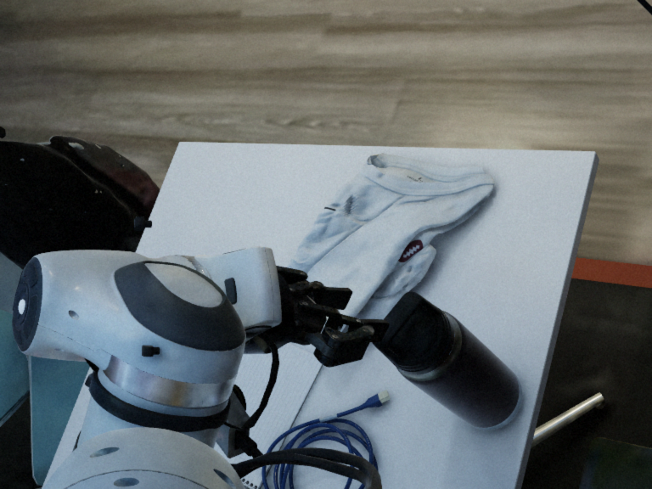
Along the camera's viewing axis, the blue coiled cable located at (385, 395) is 122 cm out.
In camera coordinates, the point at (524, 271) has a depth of 121 cm.
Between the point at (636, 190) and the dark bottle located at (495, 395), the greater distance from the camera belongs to the point at (636, 190).
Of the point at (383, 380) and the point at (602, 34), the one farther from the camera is the point at (602, 34).
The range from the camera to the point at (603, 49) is 216 cm.
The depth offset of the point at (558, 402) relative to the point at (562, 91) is -32 cm.
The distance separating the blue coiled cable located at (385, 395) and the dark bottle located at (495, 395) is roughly 19 cm.
